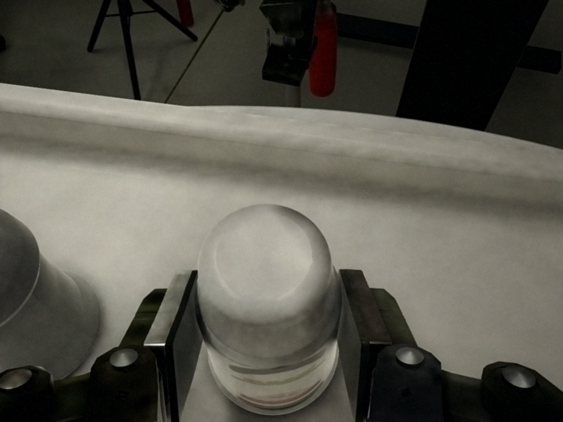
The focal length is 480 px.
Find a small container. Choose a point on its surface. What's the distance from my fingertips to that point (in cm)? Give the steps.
Where the fingertips would meet: at (269, 298), depth ~ 13.9 cm
Small container: at (261, 360), depth ~ 11.4 cm
Ahead = object depth - fingertip depth = 11.4 - 13.9 = -2.5 cm
Right of the fingertips ~ -0.1 cm
Down from the fingertips ~ 1.0 cm
Distance = sqrt(ahead**2 + right**2 + down**2) = sqrt((-2.5)**2 + (-0.1)**2 + 1.0**2) = 2.7 cm
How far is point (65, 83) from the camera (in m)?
1.281
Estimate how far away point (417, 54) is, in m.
0.340
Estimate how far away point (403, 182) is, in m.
0.192
